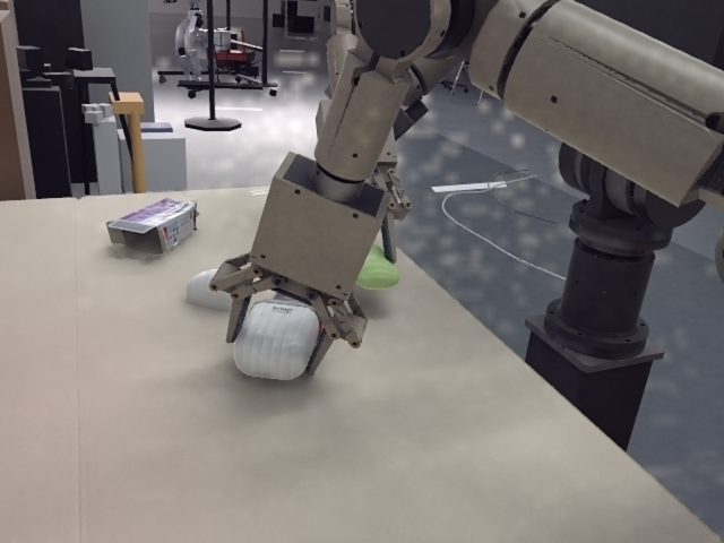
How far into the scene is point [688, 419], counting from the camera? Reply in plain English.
Point [688, 419] lies at roughly 195.3 centimeters from the camera.
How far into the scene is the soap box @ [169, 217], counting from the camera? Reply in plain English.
The soap box @ [169, 217] lies at roughly 81.1 centimeters from the camera.
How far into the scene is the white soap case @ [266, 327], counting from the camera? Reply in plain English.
The white soap case @ [266, 327] lies at roughly 56.7 centimeters from the camera.
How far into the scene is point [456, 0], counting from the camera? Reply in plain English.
Point [456, 0] lies at roughly 37.7 centimeters from the camera.
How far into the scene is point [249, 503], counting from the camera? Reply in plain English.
Point [249, 503] lies at roughly 43.4 centimeters from the camera.
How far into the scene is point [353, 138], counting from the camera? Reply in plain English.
Point [353, 138] lies at roughly 41.3 centimeters from the camera.
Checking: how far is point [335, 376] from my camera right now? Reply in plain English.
Relative to the camera, point [335, 376] sits at a depth of 58.1 centimeters.
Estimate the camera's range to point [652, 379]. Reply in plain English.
Looking through the camera, point [652, 379] is about 214.5 centimeters away.
